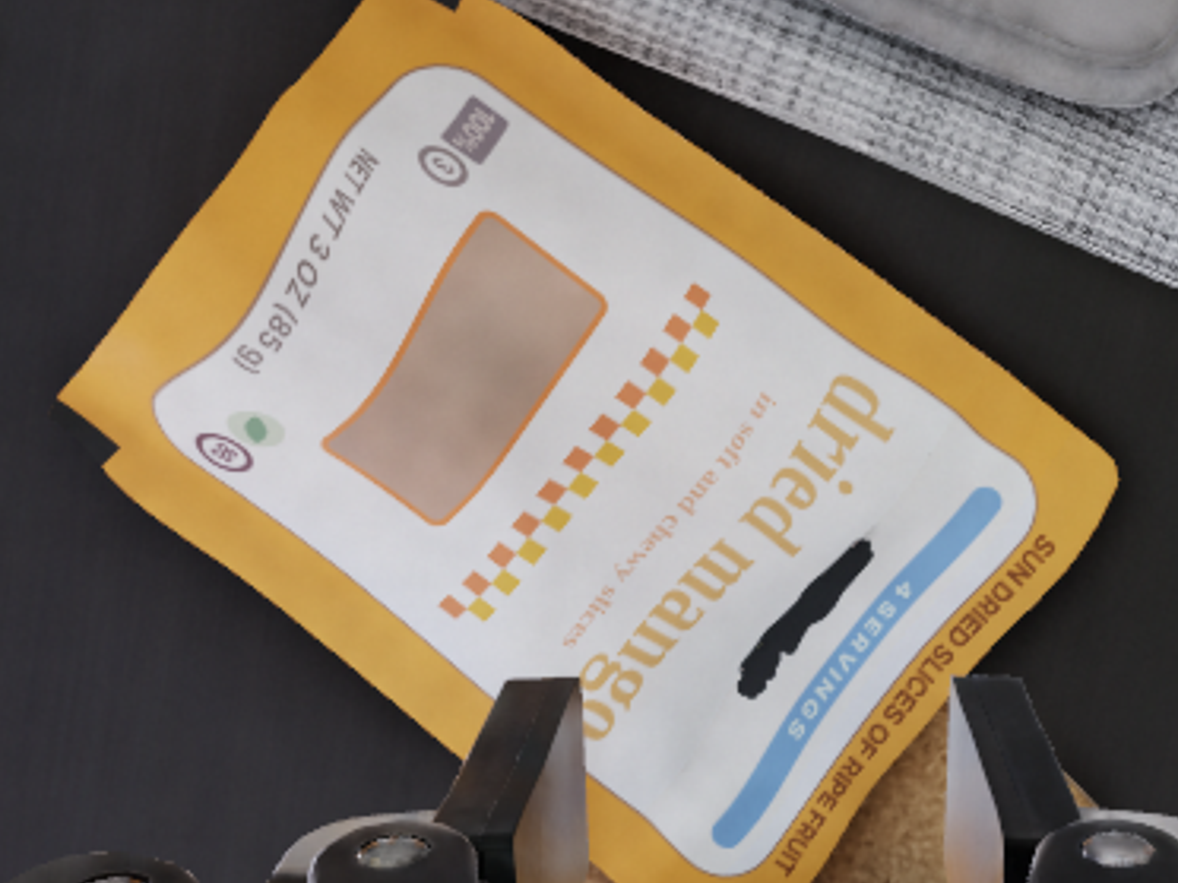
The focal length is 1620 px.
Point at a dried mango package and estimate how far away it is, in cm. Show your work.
Position in the image: (429, 447)
Edge pixels: (222, 180), (930, 719)
Size in the image = √((930 − 222)² + (719 − 180)²) = 890 px
Real size ≈ 18.6 cm
Depth = focal length × real size / size in the image = 1620 × 18.6 / 890 = 33.9 cm
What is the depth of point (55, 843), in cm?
38.8
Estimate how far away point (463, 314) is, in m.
0.318
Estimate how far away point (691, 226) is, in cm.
34.3
